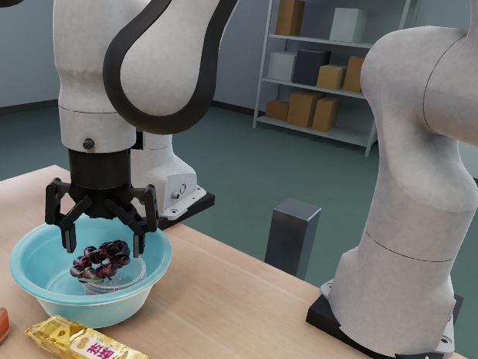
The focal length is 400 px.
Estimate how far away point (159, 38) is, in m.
0.319
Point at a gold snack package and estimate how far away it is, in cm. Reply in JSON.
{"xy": [57, 335], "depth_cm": 49.4}
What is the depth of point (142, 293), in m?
0.543
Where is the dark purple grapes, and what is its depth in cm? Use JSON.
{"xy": [92, 256], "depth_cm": 55.9}
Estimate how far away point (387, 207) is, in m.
0.477
